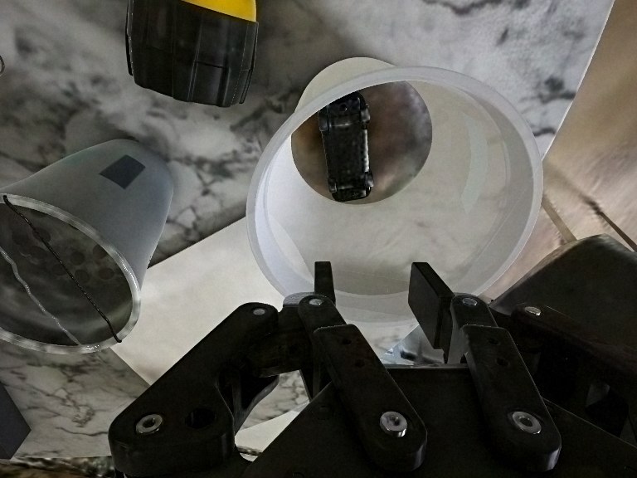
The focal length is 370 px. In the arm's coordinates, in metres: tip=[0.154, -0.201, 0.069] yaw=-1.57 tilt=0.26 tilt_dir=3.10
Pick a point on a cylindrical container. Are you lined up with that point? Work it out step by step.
Cylindrical container: at (62, 260)
Going straight down, the gripper lands at: (351, 197)
Offset right in the picture ≈ -0.144 m
Offset up in the picture ≈ 0.002 m
Picture right, in the arm's axes = (cos(yaw), sin(yaw)) = (cos(-1.57), sin(-1.57)) = (0.001, -1.000)
Picture up, in the arm's axes = (-sin(yaw), cos(yaw)) = (1.000, 0.001)
Move = offset right * picture right + offset up * picture up = -0.144 * (0.001, -1.000) + 0.002 * (1.000, 0.001) = (0.002, 0.144) m
Target = tip + move = (0.154, -0.201) + (0.002, 0.144) = (0.156, -0.057) m
Length of the move = sqrt(0.002^2 + 0.144^2) = 0.144 m
Lined up (within 0.02 m)? 0.144 >= 0.02, so no
